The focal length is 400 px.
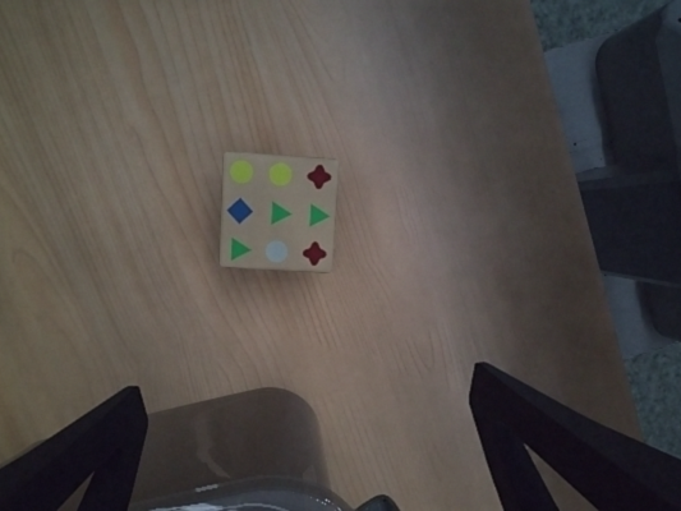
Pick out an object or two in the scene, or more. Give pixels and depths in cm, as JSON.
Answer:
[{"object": "puzzle cube", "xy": [276, 231], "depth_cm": 19.5}]

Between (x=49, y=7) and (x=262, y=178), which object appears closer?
(x=262, y=178)

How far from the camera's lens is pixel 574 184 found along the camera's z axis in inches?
10.61

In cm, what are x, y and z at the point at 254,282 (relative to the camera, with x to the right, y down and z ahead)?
(-5.5, 1.7, 25.4)

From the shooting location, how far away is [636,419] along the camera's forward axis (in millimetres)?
289

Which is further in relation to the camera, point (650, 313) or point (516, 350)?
point (650, 313)

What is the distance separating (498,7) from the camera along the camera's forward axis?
10.00 inches

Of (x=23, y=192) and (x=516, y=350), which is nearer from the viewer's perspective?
(x=23, y=192)

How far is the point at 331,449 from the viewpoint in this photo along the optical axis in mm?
269

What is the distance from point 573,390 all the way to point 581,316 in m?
0.05

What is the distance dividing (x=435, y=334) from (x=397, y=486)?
10.7 cm

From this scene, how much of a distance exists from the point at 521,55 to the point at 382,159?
0.11 m

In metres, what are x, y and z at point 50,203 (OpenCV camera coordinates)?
(-0.178, -0.032, 0.236)

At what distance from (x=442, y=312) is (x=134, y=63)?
245 mm

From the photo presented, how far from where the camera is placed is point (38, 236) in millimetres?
237

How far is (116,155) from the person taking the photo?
0.780 feet

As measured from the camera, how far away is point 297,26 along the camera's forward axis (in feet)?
0.80

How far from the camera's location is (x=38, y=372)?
244 millimetres
